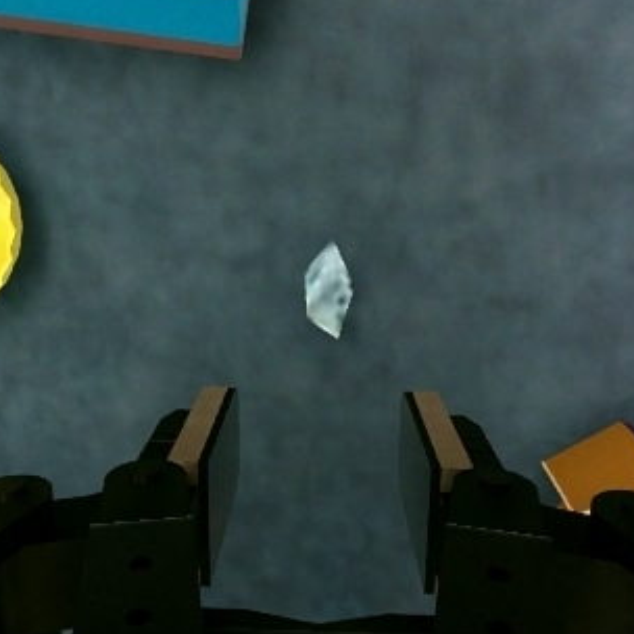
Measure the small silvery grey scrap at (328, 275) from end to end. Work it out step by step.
True size: about 2.6 cm
Edge pixels: (327, 244), (332, 335)
Size in the image = sqrt((332 - 327)^2 + (335 - 244)^2) = 91 px
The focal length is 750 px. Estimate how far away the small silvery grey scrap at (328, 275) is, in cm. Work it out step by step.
Distance from the camera = focal length * true size / size in the image = 750 * 2.6 / 91 = 21.4 cm
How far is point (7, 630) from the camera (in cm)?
10.4
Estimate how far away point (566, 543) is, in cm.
10.3
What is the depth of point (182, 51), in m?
0.200
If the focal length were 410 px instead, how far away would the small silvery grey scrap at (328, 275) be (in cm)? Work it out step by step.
Distance from the camera = focal length * true size / size in the image = 410 * 2.6 / 91 = 11.7 cm
